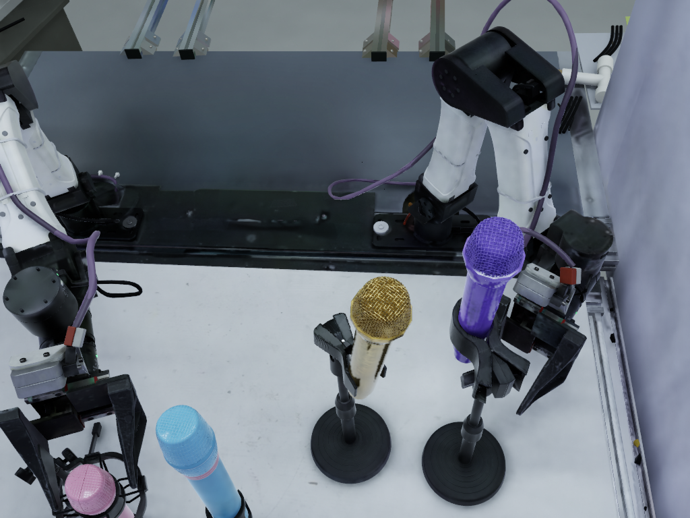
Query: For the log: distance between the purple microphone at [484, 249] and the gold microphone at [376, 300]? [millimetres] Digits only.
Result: 94
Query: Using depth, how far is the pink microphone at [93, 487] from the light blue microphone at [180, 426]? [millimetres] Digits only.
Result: 180
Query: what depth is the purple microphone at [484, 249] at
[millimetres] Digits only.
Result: 521
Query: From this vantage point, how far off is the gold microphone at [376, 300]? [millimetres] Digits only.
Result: 507
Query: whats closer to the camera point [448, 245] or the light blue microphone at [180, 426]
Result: light blue microphone at [180, 426]
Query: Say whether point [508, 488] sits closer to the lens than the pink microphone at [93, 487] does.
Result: No
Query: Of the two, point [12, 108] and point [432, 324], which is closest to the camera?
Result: point [12, 108]
